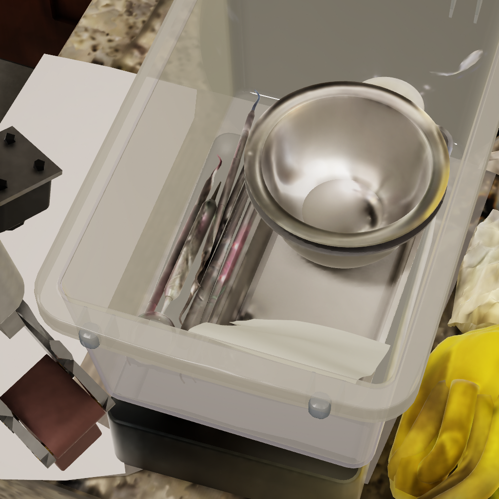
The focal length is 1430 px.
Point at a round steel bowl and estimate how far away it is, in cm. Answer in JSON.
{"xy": [339, 169], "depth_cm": 82.8}
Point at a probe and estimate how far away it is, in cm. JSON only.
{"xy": [230, 177], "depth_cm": 83.7}
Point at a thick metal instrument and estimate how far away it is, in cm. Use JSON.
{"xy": [191, 253], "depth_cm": 80.5}
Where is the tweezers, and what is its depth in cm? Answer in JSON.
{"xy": [203, 291], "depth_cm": 79.7}
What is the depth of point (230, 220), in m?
0.826
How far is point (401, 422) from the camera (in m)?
0.754
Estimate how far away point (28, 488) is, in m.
0.817
